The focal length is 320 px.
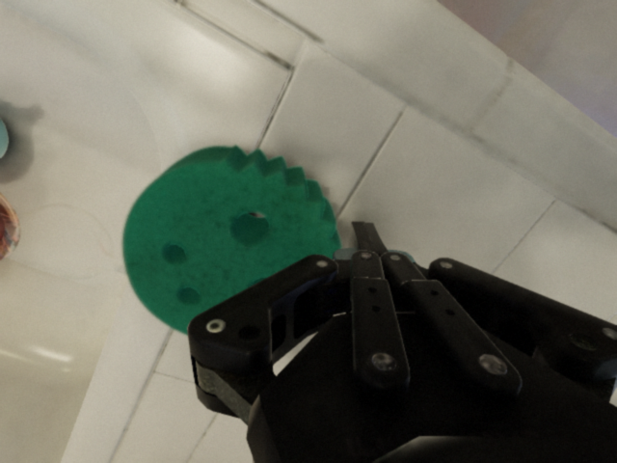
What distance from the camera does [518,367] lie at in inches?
3.15

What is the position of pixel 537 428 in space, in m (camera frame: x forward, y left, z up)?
(0.065, -0.047, -0.041)

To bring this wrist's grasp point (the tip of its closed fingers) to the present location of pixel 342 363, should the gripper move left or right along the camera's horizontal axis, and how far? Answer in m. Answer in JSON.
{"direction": "left", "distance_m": 0.019}

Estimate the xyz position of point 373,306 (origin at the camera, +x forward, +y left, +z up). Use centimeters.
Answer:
(8.9, -1.8, -2.1)

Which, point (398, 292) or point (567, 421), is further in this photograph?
point (398, 292)

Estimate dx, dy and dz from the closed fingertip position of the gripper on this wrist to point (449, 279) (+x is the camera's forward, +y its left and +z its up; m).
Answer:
(-0.057, -0.023, -0.014)

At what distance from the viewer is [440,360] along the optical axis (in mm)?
82

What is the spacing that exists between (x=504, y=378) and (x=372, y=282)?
41mm

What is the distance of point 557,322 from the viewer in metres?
0.092

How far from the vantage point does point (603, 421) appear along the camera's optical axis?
0.222 ft

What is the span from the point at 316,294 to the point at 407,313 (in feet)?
0.114

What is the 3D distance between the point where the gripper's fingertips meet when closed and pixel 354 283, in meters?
0.074

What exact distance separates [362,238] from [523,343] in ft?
0.235

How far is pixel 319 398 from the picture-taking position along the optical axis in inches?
2.75

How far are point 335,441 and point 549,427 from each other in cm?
4.5

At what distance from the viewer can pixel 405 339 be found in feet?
0.290

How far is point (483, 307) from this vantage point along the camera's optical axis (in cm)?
11.8

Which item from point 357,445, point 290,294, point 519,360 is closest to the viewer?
point 357,445

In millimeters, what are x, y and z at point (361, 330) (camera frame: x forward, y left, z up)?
(80, -13, -25)

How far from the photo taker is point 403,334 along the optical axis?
0.090m

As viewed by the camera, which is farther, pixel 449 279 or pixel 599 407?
pixel 449 279

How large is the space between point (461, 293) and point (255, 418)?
0.308 feet

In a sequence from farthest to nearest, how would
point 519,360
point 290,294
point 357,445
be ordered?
point 290,294 → point 519,360 → point 357,445

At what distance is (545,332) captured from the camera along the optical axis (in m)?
0.093

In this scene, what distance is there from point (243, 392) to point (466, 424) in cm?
5.0

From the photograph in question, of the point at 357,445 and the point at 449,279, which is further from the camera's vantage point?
the point at 449,279
